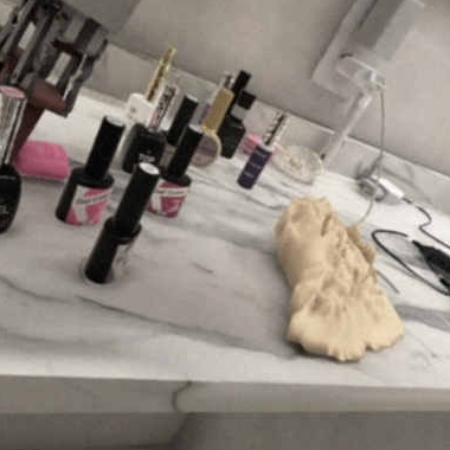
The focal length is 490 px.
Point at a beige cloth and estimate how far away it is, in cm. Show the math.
Pixel: (347, 309)
Opposite edges: (297, 199), (354, 359)
Span in the image = sqrt((354 - 297)**2 + (359 - 199)**2) = 170 px
Real span ~ 13.4 cm
Distance = focal length * real span / span in the image = 490 * 13.4 / 170 = 38.6 cm
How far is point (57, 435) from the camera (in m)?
1.022
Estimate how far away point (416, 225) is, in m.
0.742
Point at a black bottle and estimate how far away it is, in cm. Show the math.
Pixel: (107, 255)
Opposite edges: (97, 284), (121, 229)
Span in the image = sqrt((121 - 97)**2 + (284 - 229)**2) = 60 px
Real span ~ 3.7 cm
Distance = focal length * real span / span in the image = 490 * 3.7 / 60 = 30.2 cm
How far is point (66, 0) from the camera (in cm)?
26.6
